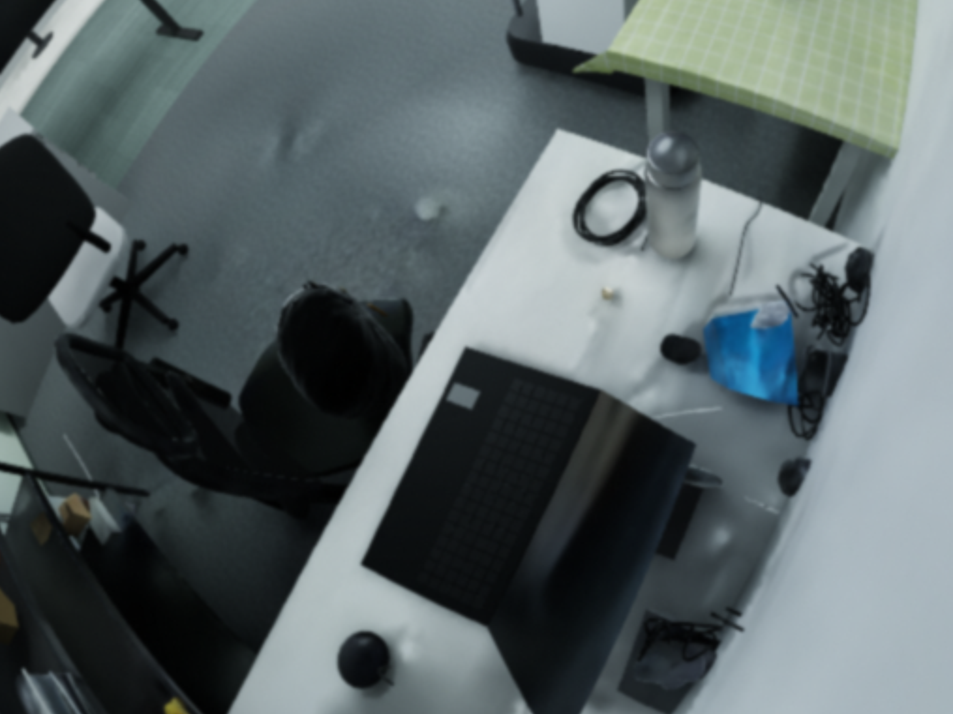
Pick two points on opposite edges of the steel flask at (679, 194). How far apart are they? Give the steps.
Actual size ≈ 7.2 cm
Edges: (645, 194), (699, 194)
Size in the image = 699 − 645 = 54 px
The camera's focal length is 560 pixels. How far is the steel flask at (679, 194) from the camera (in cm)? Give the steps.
Depth = focal length × actual size / size in the image = 560 × 7.2 / 54 = 74.7 cm
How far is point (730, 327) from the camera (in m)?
0.767
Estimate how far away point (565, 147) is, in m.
1.012
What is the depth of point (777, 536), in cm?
66.8
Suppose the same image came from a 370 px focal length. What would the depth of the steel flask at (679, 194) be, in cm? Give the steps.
Depth = focal length × actual size / size in the image = 370 × 7.2 / 54 = 49.3 cm
